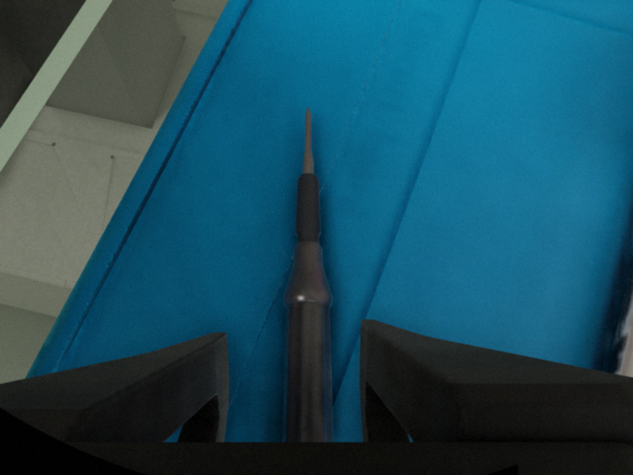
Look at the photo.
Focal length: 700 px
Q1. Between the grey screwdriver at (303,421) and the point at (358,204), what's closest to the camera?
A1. the grey screwdriver at (303,421)

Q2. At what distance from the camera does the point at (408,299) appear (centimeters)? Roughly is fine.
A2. 16 cm

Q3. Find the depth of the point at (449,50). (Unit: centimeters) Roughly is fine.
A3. 18 cm

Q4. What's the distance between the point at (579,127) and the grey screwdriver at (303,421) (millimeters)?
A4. 99 mm

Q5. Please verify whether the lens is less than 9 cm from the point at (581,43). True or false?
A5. false

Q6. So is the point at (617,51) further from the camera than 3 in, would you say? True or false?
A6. true

